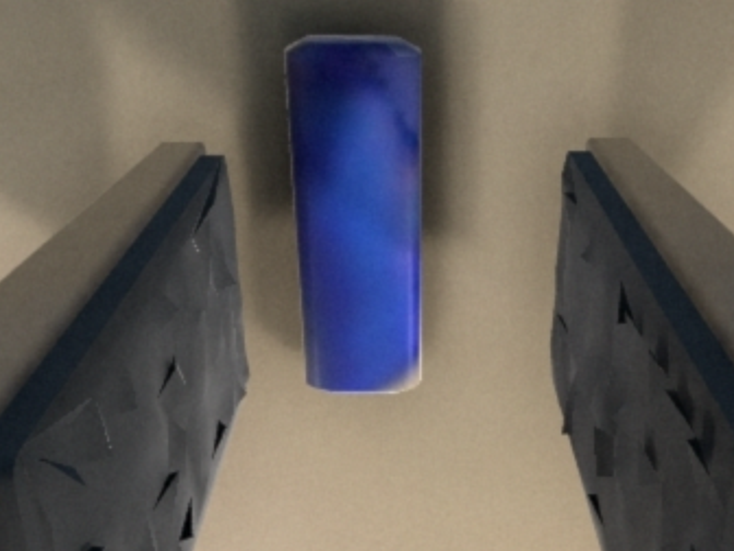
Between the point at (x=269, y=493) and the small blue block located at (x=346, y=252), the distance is 3.8 centimeters.
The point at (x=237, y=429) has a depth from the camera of 10.2 centimeters.
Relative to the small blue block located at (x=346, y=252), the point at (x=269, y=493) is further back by 2.2 centimeters.
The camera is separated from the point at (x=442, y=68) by 8.2 centimeters.
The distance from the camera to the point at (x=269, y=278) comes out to 9.3 centimeters.
